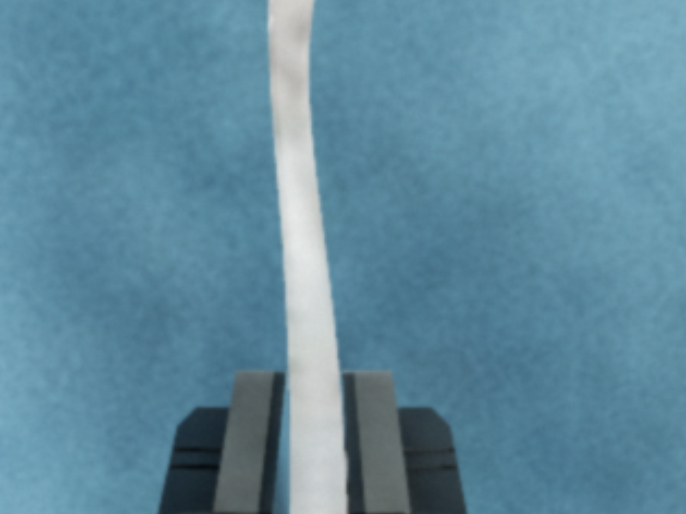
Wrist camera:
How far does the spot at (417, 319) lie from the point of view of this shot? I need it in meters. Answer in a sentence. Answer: The camera sees the spot at (417, 319) at a depth of 0.287 meters.
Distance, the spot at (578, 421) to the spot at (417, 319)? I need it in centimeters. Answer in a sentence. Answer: The distance of the spot at (578, 421) from the spot at (417, 319) is about 3.9 centimeters.
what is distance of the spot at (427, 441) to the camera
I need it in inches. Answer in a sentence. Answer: The camera sees the spot at (427, 441) at a depth of 7.5 inches.
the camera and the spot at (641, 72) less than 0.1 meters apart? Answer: no
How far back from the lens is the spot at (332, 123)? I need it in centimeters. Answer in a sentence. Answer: From the viewpoint of this photo, the spot at (332, 123) is 27.0 centimeters away.
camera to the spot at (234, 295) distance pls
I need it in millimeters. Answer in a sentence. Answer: Relative to the camera, the spot at (234, 295) sits at a depth of 284 millimeters.
